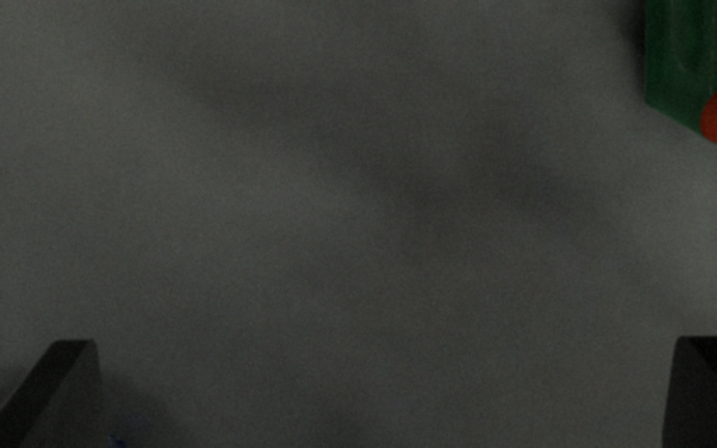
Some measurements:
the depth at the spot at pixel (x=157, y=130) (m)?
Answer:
0.272 m
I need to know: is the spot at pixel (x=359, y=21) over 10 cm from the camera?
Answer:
yep
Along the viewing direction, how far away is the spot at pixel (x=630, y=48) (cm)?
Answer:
26.7 cm
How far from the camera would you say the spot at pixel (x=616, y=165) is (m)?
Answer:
0.280 m
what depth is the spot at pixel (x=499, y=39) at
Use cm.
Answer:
26.5 cm
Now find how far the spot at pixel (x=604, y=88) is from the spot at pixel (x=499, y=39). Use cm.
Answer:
3.8 cm
